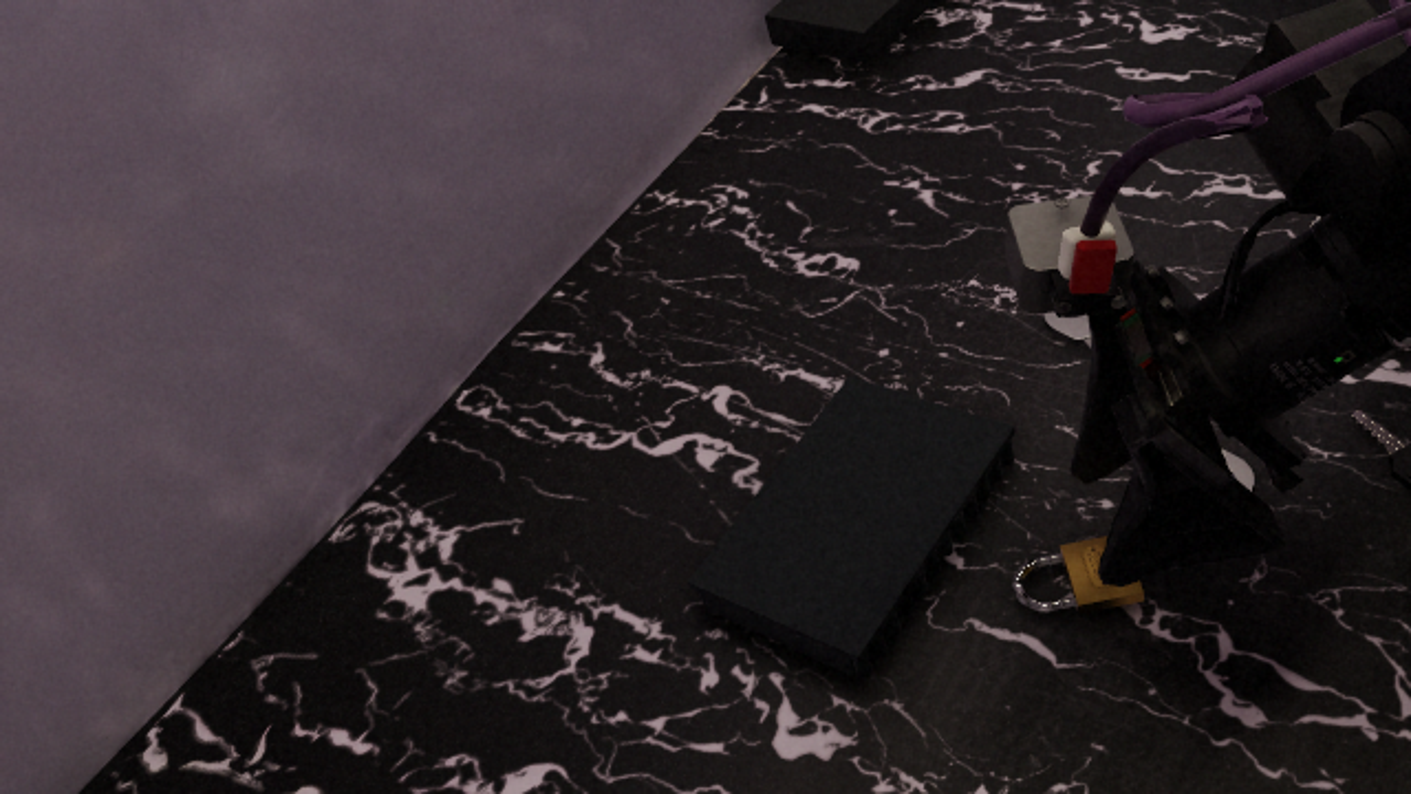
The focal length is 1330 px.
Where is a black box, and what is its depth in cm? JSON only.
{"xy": [913, 477], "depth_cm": 69.0}
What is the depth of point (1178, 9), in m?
0.973
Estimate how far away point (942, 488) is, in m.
0.680
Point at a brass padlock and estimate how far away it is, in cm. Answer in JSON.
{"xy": [1088, 592], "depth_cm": 62.8}
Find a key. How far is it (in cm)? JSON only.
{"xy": [1398, 459], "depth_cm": 64.2}
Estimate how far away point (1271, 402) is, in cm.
52.4
